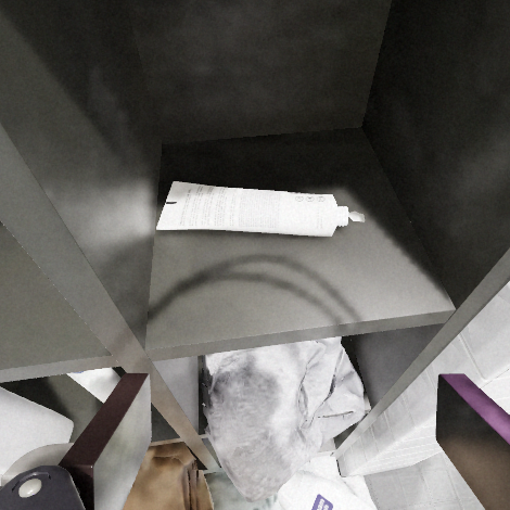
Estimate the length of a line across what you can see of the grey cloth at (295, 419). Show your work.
True size ≈ 17.7 cm
Endpoints: (205, 431), (364, 410)
Size in the image = sqrt((364 - 205)^2 + (431 - 410)^2) = 160 px
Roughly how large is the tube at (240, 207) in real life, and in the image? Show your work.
True size ≈ 13.5 cm
Endpoints: (165, 205), (348, 212)
Size in the image = sqrt((348 - 165)^2 + (212 - 205)^2) = 183 px
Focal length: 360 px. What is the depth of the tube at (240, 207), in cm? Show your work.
Depth = focal length * true size / size in the image = 360 * 13.5 / 183 = 26.6 cm
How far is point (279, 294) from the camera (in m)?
0.237
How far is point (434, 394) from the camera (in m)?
0.316
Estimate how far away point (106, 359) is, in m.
0.217
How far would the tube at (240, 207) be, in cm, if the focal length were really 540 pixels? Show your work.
Depth = focal length * true size / size in the image = 540 * 13.5 / 183 = 39.8 cm
